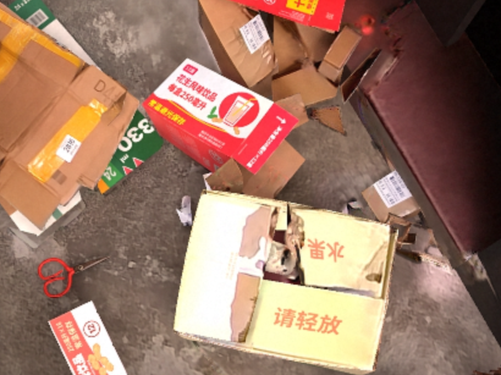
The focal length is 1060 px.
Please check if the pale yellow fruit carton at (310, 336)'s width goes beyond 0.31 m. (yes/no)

yes

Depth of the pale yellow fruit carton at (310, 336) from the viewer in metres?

about 2.39 m

